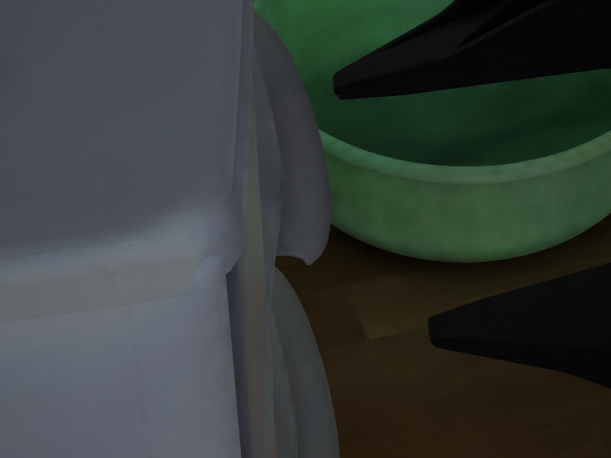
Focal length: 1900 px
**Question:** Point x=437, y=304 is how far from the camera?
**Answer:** around 65.3 cm

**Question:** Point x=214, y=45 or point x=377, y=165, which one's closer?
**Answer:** point x=214, y=45

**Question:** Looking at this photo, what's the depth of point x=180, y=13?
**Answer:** around 26.7 cm

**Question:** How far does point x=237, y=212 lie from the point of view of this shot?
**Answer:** around 24.2 cm

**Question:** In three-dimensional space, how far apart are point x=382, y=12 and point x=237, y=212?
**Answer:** around 51.5 cm

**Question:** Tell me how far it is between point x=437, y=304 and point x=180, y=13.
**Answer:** around 39.5 cm

